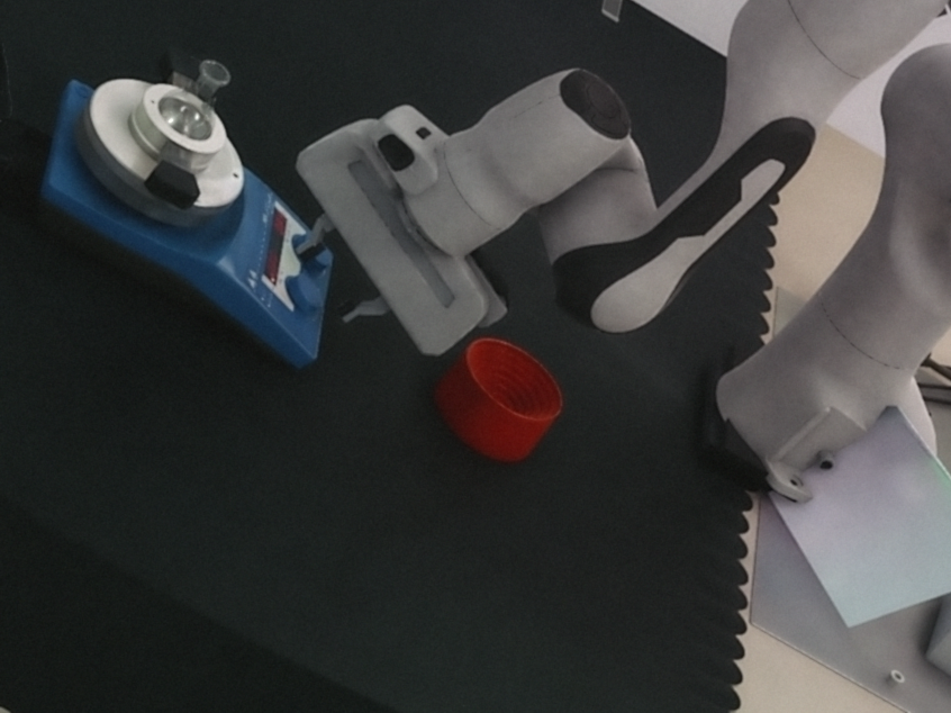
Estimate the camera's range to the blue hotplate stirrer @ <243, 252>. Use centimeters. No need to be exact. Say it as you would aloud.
four hundred forty-eight centimetres
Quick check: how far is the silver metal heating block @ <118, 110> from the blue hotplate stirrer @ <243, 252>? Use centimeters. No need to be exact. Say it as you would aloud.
fifteen centimetres
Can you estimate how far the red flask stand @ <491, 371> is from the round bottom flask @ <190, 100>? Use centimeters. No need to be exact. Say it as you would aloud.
thirty-eight centimetres
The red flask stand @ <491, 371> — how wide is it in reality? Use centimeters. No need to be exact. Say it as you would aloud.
ten centimetres
